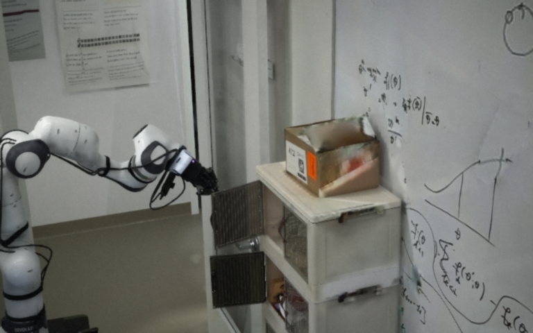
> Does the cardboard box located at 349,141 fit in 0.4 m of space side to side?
yes
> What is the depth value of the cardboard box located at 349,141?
Depth: 2.43 m.
